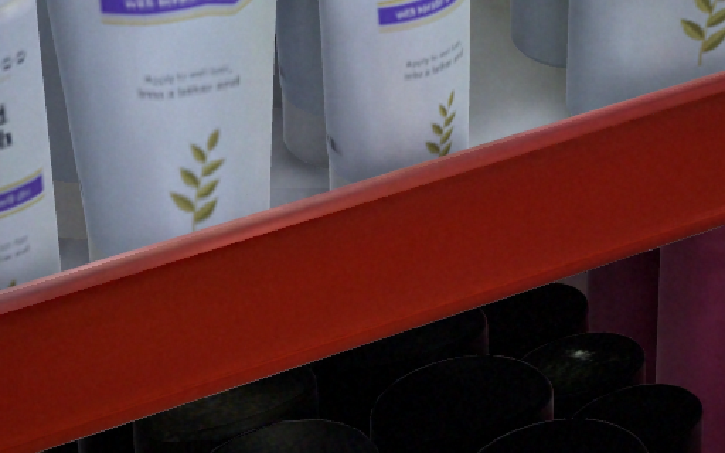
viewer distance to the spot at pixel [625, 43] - 76.2 cm.
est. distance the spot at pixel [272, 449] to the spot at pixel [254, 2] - 19.8 cm.
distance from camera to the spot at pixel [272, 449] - 82.5 cm.
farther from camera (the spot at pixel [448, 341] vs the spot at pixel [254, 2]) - The spot at pixel [448, 341].
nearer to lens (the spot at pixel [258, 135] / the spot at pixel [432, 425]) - The spot at pixel [258, 135].
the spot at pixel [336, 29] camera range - 70.3 cm.
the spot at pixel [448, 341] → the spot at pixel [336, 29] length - 19.2 cm.
